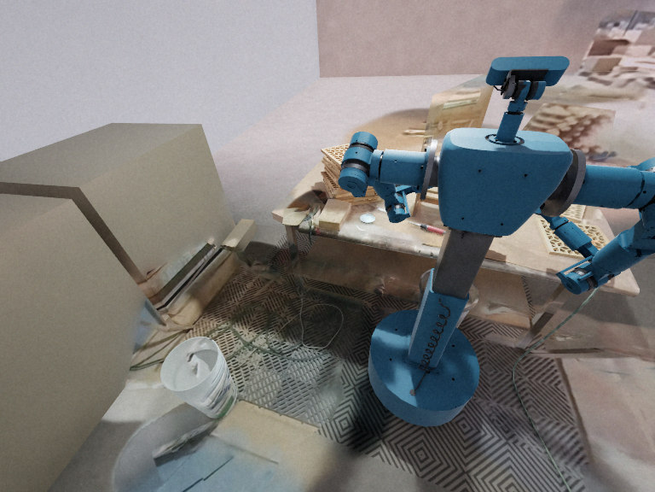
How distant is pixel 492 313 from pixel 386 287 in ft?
2.177

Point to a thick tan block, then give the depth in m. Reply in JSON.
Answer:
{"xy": [334, 220], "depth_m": 1.416}

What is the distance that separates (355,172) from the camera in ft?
2.609

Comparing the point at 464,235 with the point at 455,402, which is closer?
the point at 464,235

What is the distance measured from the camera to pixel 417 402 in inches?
47.92

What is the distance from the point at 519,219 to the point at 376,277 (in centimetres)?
125.4

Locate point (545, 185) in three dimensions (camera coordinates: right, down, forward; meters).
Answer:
(0.528, -0.146, 0.629)

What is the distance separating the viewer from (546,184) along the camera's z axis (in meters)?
0.626

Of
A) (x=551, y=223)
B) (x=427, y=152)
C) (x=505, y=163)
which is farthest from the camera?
(x=551, y=223)

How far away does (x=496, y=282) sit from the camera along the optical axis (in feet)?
5.980

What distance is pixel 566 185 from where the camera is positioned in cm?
65.0

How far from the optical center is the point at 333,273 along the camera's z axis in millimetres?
1955

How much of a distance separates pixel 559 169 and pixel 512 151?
11.0 cm

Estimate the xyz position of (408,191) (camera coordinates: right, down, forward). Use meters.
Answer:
(0.367, -0.246, 1.181)

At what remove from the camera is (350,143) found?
2.808ft

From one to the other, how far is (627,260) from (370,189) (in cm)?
113.2

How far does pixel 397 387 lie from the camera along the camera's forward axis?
1.272 meters

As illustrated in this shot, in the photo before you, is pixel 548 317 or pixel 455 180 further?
pixel 548 317
